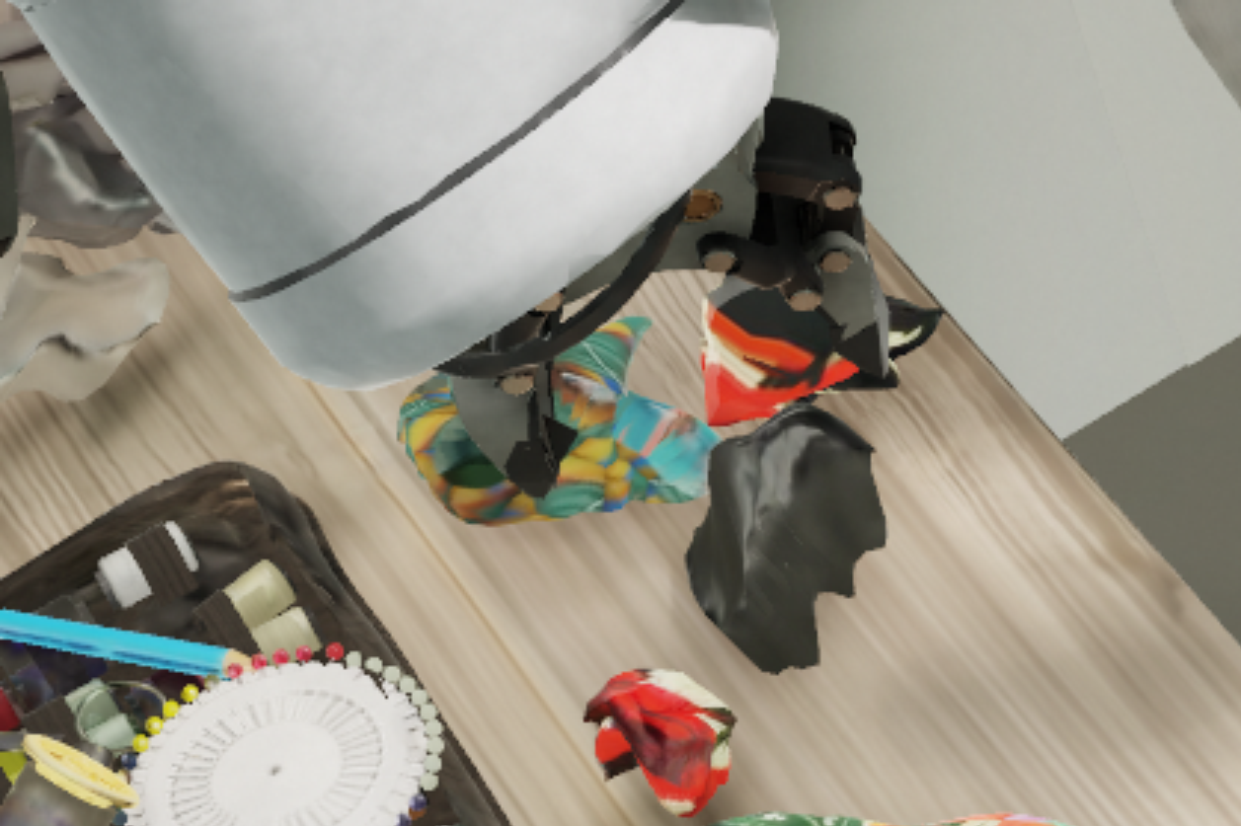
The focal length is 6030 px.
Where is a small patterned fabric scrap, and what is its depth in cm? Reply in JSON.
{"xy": [629, 706], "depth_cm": 148.2}
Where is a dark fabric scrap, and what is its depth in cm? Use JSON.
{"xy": [756, 587], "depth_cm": 150.5}
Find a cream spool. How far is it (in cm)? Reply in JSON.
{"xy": [259, 602], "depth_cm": 155.7}
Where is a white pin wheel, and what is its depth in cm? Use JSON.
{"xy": [205, 768], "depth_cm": 150.3}
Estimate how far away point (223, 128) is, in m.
0.95
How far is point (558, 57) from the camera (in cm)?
94.2
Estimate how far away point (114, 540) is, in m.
1.60
